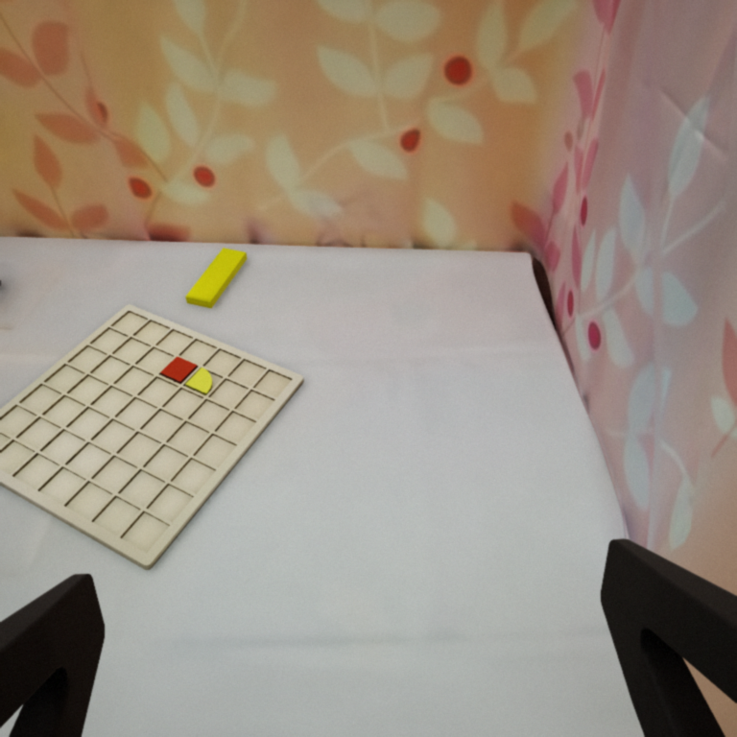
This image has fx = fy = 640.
Compared with point (74,704), the grid board at (84,412) is farther from the lens by 18.9 inches.
Compared with point (648,586), the yellow block at (206,285) is farther from the lens by 23.5 inches.
Compared with point (0,695), point (165,538) is farther from the lens by 16.1 inches.
Compared with point (629,604), the red square tile at (177,374) is farther from the lens by 19.8 inches.
Compared with point (8,697), point (113,343) is farther from the lens by 22.0 inches.
Between the yellow block at (206,285) and the grid board at (84,412), the distance is 7.5 inches.
